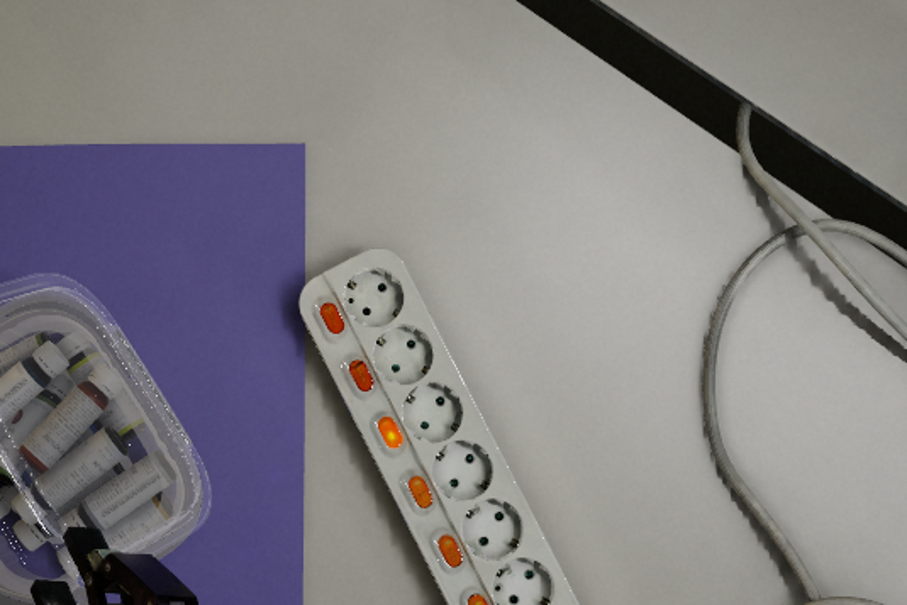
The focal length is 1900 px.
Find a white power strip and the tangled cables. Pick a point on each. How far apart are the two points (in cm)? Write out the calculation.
White power strip: pixel (463, 463), depth: about 124.6 cm
Tangled cables: pixel (841, 263), depth: about 123.8 cm
Offset in the image plane: about 27.8 cm
Depth offset = 124.6 - 123.8 = 0.8 cm
Total distance = sqrt(offset in the image plane^2 + depth offset^2) = sqrt(27.8^2 + 0.8^2) = 27.8 cm
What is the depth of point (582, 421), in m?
1.272
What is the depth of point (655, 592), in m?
1.257
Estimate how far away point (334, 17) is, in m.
1.309
